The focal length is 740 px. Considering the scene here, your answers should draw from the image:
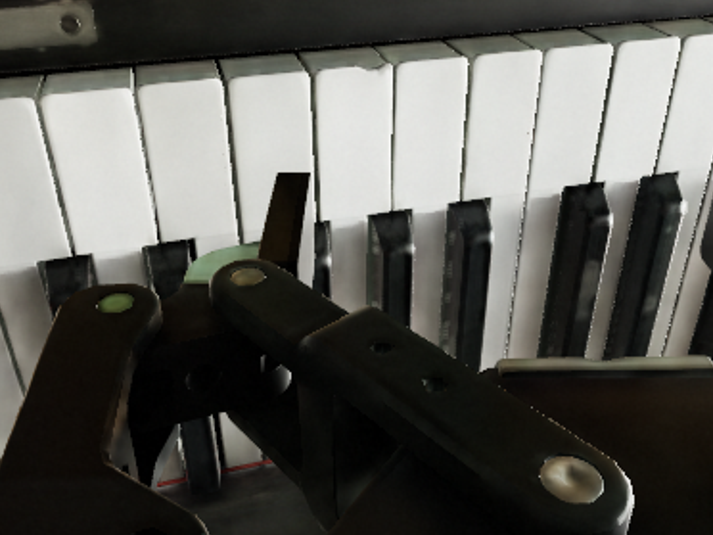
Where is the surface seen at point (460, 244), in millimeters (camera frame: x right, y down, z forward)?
(33, -7, 236)

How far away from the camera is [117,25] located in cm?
20.2

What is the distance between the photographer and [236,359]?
0.369 ft

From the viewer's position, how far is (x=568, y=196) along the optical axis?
24.9 centimetres

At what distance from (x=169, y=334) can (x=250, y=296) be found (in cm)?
1.3

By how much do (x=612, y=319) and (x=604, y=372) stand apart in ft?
0.663

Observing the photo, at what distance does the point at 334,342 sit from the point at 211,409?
3.4 cm

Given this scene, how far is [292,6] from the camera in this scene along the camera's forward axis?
211 mm

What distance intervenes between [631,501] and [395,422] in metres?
0.025

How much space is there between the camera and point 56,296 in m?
0.207

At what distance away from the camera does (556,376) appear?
0.096 meters

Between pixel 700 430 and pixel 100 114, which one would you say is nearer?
pixel 700 430

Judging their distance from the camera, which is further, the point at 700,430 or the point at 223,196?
the point at 223,196

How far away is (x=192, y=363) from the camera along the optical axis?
110mm

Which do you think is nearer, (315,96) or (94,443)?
(94,443)

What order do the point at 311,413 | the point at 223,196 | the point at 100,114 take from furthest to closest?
the point at 223,196 > the point at 100,114 > the point at 311,413

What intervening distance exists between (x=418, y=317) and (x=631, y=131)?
0.094m

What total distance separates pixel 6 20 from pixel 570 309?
0.198m

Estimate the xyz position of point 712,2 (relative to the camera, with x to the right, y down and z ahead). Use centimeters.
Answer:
(12.1, -9.0, 24.4)

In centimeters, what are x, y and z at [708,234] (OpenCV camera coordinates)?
(7.6, -0.7, 15.7)

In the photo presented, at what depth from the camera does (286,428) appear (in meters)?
0.116

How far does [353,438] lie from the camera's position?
9.9 cm

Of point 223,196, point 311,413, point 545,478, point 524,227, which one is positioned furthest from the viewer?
point 524,227
